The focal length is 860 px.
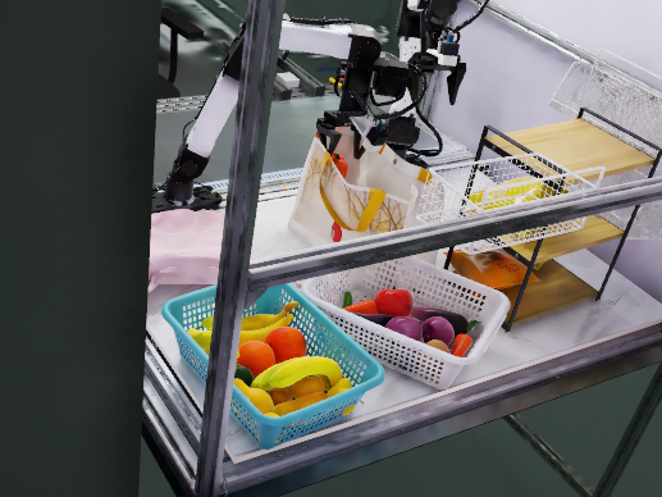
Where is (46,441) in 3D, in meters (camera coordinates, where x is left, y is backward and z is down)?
(0.360, -1.052, 0.244)

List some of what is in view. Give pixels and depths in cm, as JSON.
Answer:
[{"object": "white mesh rack", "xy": [553, 100], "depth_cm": 199.2}, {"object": "teal plastic basket", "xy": [265, 432], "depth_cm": 133.6}, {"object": "red tomato", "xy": [401, 299], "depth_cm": 168.5}, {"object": "white plastic basket", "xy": [479, 345], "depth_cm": 153.8}]

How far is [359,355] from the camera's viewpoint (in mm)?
1473

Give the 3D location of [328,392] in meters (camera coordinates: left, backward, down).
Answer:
(0.005, -1.471, 0.249)

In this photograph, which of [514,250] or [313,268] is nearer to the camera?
[313,268]

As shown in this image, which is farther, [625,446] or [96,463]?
[625,446]

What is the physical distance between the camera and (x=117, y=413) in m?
1.092

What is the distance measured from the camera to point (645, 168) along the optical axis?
2.003m

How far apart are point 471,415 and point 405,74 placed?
70.9 cm

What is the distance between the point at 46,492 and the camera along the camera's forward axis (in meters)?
1.101

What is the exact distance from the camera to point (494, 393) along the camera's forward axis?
162.3 cm

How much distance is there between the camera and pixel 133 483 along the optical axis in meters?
1.186

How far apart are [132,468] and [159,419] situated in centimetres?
30.4

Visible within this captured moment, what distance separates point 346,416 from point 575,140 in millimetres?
740

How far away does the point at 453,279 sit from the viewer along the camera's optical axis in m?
1.719

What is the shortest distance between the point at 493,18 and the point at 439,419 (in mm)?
1210

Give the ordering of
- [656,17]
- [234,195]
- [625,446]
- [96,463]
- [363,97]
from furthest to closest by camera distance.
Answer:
[625,446], [656,17], [363,97], [96,463], [234,195]

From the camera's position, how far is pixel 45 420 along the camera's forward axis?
1.032m
